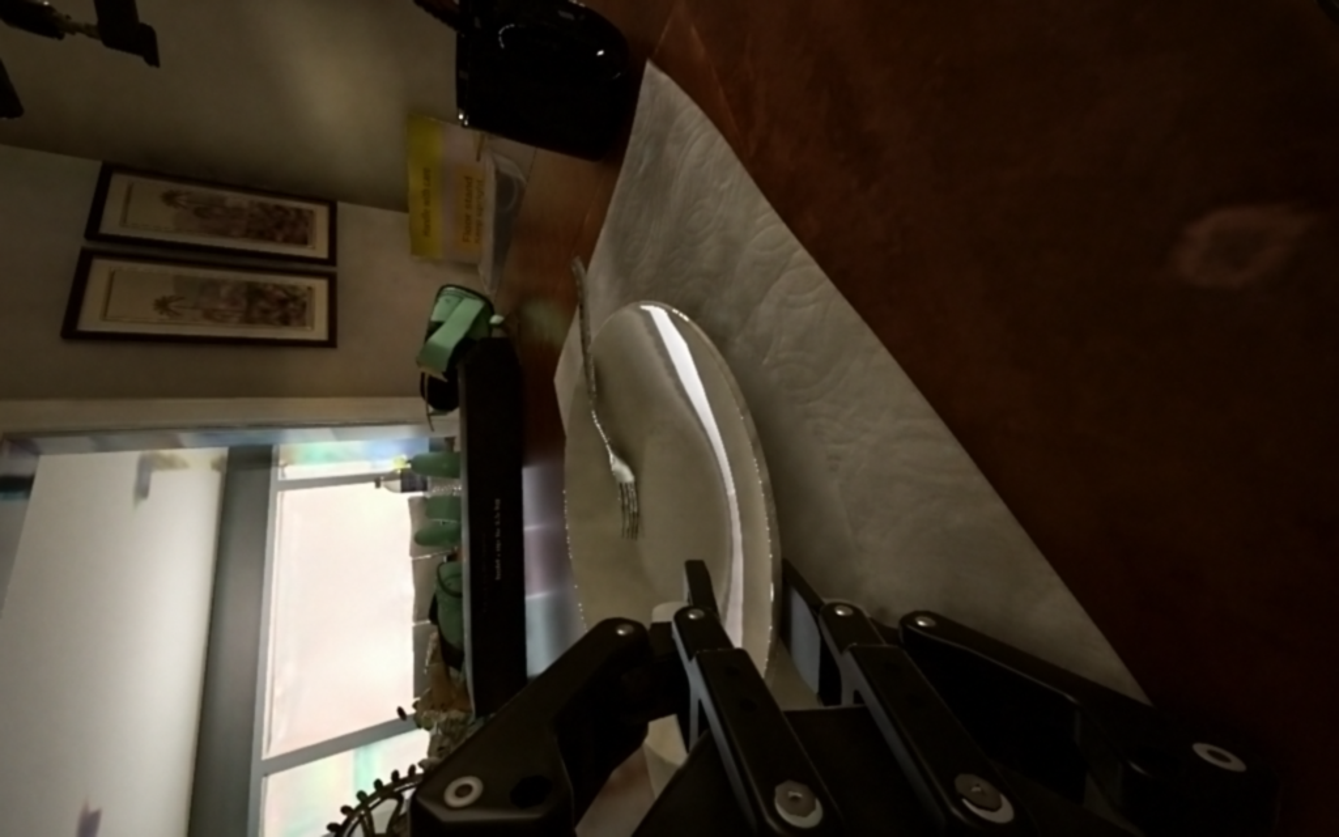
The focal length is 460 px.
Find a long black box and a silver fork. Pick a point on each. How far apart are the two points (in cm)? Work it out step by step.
Long black box: at (491, 400), depth ≈ 57.3 cm
Silver fork: at (625, 479), depth ≈ 29.1 cm
Gap in the image plane ≈ 20.5 cm
Depth gap = 57.3 − 29.1 = 28.2 cm
Distance = √(gap in the image plane² + depth gap²) = √(20.5² + 28.2²) = 34.9 cm
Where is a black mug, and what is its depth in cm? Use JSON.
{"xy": [565, 71], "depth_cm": 27.4}
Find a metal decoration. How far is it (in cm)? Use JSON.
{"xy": [391, 791], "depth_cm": 53.6}
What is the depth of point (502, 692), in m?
0.58
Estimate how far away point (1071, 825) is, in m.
0.07
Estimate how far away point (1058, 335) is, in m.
0.11
